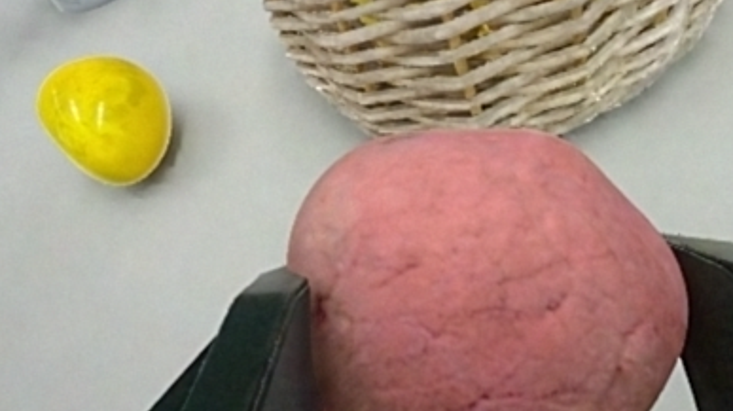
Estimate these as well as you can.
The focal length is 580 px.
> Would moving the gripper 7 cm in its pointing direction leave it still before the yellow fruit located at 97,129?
Yes
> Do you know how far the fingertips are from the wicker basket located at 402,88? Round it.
Around 11 cm, I'd say.
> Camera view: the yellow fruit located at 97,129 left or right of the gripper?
Left, as far as I can tell.
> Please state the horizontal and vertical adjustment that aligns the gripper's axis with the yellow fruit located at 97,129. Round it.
Move the gripper 14 cm left and 3 cm down.
